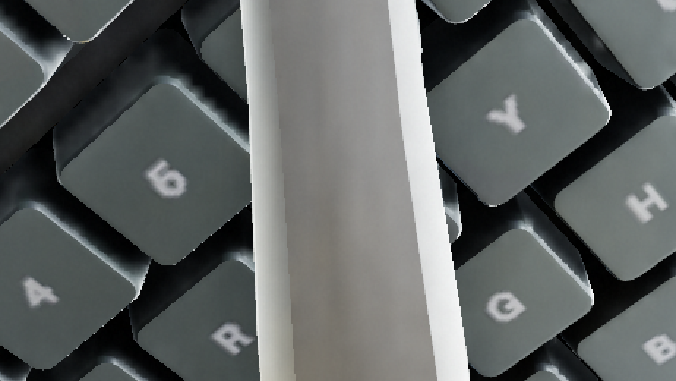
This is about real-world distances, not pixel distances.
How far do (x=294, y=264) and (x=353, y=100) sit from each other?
0.012m

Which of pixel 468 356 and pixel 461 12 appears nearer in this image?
pixel 461 12

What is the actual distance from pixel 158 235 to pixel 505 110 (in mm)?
37

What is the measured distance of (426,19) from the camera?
0.377 feet

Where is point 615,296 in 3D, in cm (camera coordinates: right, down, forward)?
(3.2, 1.2, 12.1)

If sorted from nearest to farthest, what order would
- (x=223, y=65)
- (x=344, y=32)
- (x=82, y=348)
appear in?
(x=344, y=32) < (x=223, y=65) < (x=82, y=348)

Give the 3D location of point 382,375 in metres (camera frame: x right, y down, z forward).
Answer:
(0.003, 0.013, 0.072)

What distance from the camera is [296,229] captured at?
67 mm

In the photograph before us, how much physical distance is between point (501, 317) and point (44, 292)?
0.164 feet

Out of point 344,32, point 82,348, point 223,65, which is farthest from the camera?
point 82,348

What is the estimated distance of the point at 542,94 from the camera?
0.102 meters

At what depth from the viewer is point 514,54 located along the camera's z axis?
99mm

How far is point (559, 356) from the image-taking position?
128 millimetres

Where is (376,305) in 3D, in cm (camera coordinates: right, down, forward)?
(0.3, 0.8, 6.9)

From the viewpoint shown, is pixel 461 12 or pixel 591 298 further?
pixel 591 298

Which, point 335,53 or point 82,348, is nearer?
point 335,53

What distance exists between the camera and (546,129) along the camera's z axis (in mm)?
104

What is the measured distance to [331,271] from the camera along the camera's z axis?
0.224 feet

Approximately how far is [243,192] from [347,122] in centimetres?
3.9

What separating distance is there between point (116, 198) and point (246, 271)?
16 mm

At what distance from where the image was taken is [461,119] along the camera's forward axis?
0.334 feet

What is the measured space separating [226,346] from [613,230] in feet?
0.144

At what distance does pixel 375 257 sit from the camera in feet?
0.223
